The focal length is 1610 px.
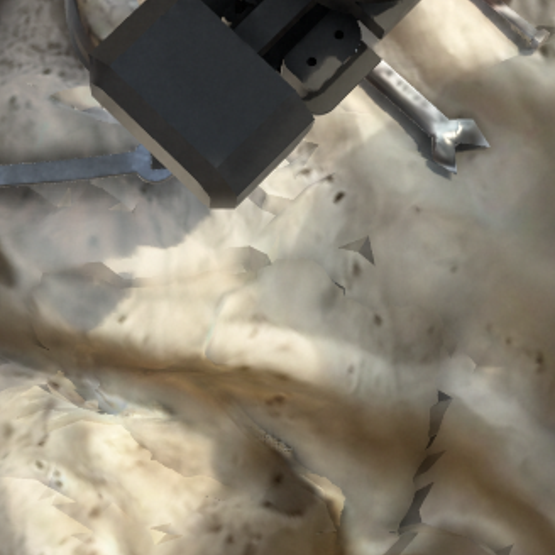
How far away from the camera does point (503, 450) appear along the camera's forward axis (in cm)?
56.2

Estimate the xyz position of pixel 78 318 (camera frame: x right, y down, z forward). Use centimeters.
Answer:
(-6.9, 1.4, 56.0)

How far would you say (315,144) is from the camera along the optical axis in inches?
22.98

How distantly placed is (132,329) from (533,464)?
147mm

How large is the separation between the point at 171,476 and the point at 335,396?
7.3 cm

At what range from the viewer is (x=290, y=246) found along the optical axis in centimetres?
57.5

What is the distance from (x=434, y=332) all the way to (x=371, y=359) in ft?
0.093

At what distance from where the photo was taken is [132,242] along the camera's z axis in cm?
57.5

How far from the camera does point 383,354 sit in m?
0.562

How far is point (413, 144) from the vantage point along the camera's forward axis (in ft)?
1.920

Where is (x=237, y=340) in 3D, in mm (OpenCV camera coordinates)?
(-14, 22, 553)

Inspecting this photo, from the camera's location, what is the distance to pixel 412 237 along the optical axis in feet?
1.889

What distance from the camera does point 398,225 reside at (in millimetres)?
575

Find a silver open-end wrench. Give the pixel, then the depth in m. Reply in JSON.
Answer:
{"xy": [420, 109], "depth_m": 0.580}

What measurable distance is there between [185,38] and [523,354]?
0.590 ft
